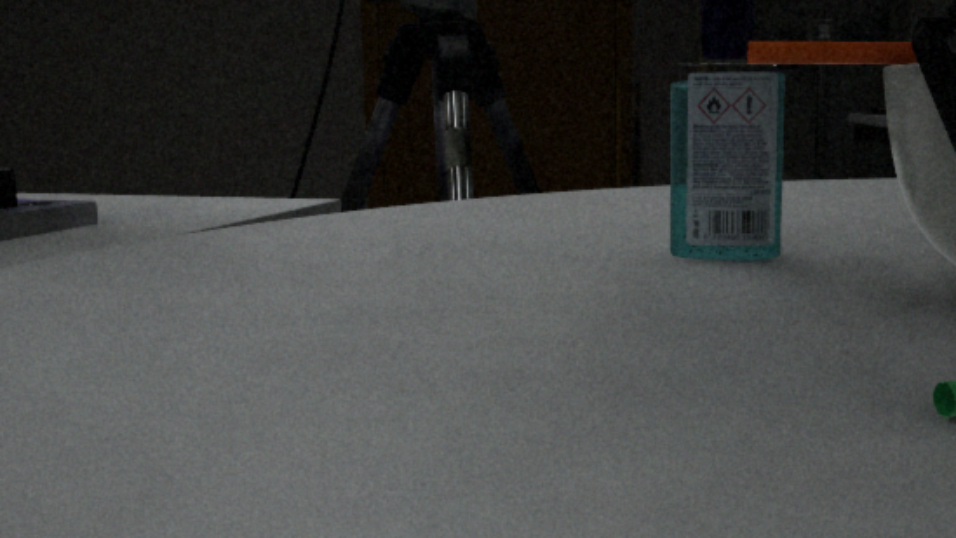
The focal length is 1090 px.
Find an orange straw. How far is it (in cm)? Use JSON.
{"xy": [796, 53], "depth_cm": 39.4}
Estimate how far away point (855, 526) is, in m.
0.189
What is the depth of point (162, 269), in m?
0.465
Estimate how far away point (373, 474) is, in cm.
21.6
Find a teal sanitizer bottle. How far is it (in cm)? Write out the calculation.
Position in the image: (707, 188)
Edge pixels: (727, 57), (727, 260)
Apparent size = 260 - 57 = 203 px
Physical size ≈ 8.7 cm
Depth = focal length × physical size / apparent size = 1090 × 8.7 / 203 = 46.7 cm
